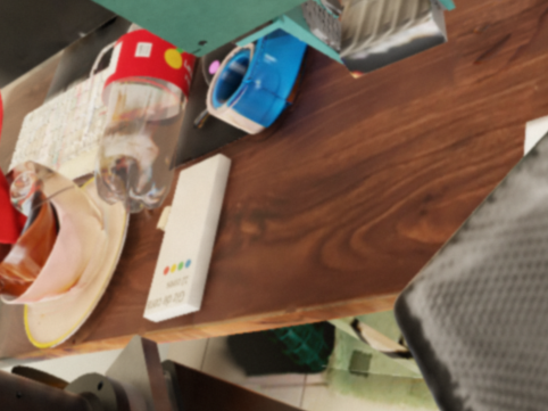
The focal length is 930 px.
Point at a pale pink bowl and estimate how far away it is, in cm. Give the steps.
Location: (73, 249)
Edges: (18, 303), (99, 226)
Apparent size = √((99 - 18)² + (303 - 226)²) = 112 px
True size ≈ 12.9 cm
Distance = focal length · true size / apparent size = 930 · 12.9 / 112 = 107.1 cm
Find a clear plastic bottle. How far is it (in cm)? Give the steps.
Location: (152, 79)
Edges: (108, 113), (180, 127)
Apparent size = √((180 - 108)² + (127 - 113)²) = 73 px
True size ≈ 9.0 cm
Distance = focal length · true size / apparent size = 930 · 9.0 / 73 = 114.7 cm
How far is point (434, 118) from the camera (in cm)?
77.9
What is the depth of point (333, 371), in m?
2.062
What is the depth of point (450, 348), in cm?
24.7
